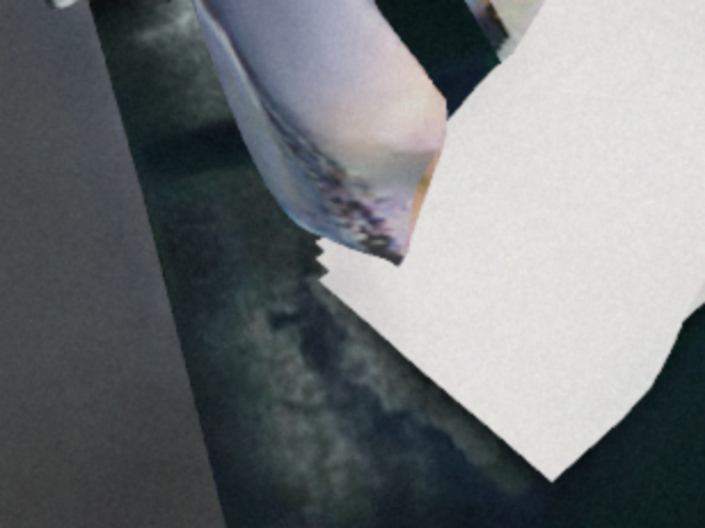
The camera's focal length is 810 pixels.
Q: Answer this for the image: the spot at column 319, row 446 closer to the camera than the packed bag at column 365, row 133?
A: No
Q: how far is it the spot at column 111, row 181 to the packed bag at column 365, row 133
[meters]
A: Roughly 1.34 m in a straight line.
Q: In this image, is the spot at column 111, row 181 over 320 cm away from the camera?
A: No
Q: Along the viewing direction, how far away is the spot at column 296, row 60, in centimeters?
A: I'd estimate 23 cm.
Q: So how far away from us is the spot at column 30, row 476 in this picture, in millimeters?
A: It's about 1167 mm away.
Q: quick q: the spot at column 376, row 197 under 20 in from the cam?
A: Yes
